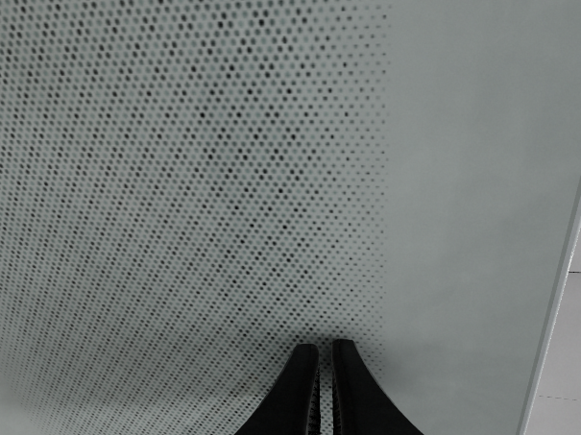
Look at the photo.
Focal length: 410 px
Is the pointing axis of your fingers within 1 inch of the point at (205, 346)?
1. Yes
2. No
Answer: 2. No
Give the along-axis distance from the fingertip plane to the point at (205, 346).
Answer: 0.5 inches.
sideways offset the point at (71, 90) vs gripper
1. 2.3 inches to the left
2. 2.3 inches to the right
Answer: 1. 2.3 inches to the left
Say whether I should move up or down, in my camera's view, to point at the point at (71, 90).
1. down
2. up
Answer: 2. up
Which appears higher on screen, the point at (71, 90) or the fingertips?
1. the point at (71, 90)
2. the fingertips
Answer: 1. the point at (71, 90)
